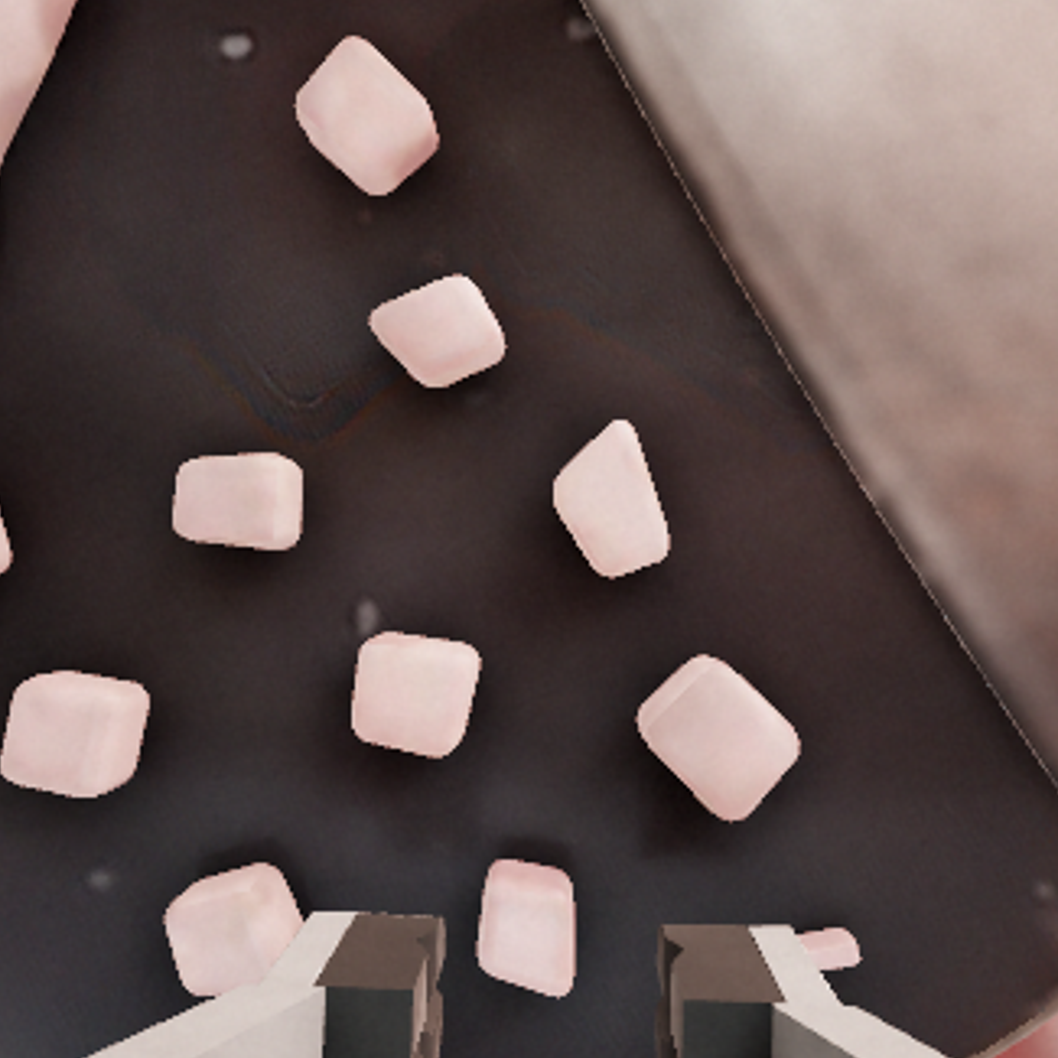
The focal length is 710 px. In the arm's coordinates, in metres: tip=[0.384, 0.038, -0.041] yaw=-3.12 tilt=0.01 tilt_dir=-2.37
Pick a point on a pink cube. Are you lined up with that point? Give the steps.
Pink cube: pixel (522, 900)
Going straight down, the gripper lands at: (551, 916)
Gap right in the image ≈ -0.004 m
Gap up in the image ≈ 0.002 m
Image right, in the arm's axes = (cos(yaw), sin(yaw)) = (cos(-3.12), sin(-3.12)) = (-1.000, -0.022)
Image up, in the arm's axes = (-sin(yaw), cos(yaw)) = (0.022, -1.000)
Move = gap right × image right + gap up × image up = -0.004 × (-1.000, -0.022) + 0.002 × (0.022, -1.000) = (0.004, -0.002) m
Target = tip + move = (0.384, 0.038) + (0.004, -0.002) = (0.388, 0.036) m
Length of the move = √(0.004² + (-0.002)²) = 0.004 m
Lined up (within 0.02 m)? 0.004 < 0.02, so yes
